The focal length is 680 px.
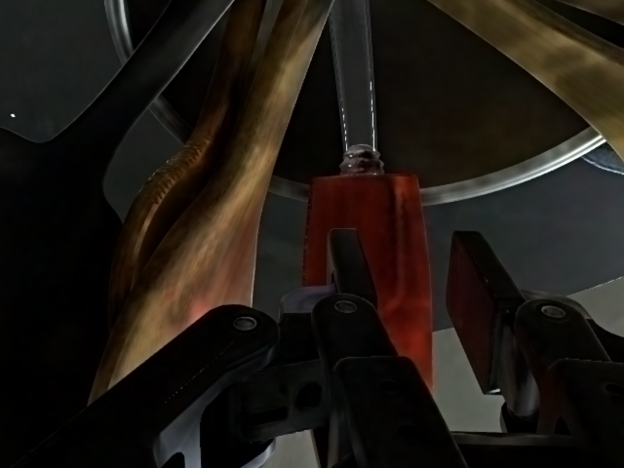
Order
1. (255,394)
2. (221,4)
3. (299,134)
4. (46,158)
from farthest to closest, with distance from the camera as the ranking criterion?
(299,134)
(221,4)
(46,158)
(255,394)

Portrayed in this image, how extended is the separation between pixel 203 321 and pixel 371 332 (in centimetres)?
2.9

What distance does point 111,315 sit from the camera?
0.161 m

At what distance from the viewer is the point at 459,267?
16.2 cm

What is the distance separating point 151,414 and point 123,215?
415 mm

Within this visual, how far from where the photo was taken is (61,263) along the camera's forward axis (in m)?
0.160

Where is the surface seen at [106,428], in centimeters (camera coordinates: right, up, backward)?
(-2.7, -2.6, -9.2)

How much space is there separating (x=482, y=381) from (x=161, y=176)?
8.9cm

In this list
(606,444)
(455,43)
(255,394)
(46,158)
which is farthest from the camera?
(455,43)

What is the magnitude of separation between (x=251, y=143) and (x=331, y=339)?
0.083 metres

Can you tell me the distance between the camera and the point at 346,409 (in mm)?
95

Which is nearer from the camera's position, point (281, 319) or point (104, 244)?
point (281, 319)

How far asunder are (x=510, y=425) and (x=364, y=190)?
3.54 inches

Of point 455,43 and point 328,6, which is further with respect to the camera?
point 455,43

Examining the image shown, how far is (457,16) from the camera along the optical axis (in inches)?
8.05

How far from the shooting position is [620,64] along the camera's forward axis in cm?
16.6

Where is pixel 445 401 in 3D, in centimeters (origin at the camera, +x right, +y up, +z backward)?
(23.8, -30.0, -128.0)

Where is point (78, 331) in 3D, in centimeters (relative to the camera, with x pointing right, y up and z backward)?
(-5.8, -2.4, -16.9)

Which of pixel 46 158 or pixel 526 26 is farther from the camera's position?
pixel 526 26

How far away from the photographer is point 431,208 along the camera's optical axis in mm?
489

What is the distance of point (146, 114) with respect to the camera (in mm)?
405

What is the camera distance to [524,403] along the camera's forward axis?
130 millimetres

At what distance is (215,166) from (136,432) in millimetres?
104
